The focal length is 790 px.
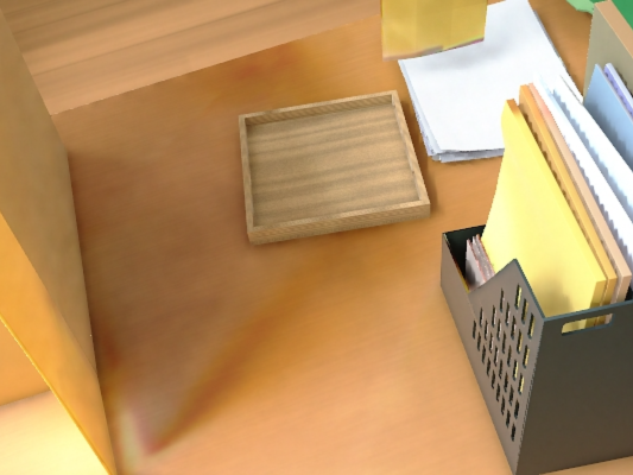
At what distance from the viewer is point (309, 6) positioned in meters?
2.713

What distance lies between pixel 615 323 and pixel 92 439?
0.472 metres

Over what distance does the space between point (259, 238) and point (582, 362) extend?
47.5 centimetres

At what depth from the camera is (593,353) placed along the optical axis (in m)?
0.614

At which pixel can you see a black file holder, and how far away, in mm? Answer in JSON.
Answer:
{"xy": [606, 377], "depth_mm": 645}

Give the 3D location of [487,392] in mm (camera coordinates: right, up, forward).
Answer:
(173, -157, 801)

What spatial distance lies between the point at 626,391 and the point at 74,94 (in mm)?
2212

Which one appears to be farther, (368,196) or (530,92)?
(368,196)

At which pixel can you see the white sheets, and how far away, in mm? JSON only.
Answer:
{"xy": [462, 157], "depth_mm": 1053}

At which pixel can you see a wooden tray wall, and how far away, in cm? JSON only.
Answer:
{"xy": [285, 226], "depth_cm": 98.3}

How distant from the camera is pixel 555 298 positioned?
664 millimetres

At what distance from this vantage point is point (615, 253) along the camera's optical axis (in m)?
0.568

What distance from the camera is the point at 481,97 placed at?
1120 mm

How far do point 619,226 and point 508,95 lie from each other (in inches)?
22.27

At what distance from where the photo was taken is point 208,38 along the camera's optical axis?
2.653 metres

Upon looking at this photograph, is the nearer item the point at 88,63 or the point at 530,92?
the point at 530,92

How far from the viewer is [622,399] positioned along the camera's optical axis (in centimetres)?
67.9

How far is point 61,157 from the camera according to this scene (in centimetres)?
109.5

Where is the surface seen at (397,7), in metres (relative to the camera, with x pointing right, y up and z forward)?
(0.106, 0.303, 1.042)

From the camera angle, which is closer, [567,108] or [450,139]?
[567,108]
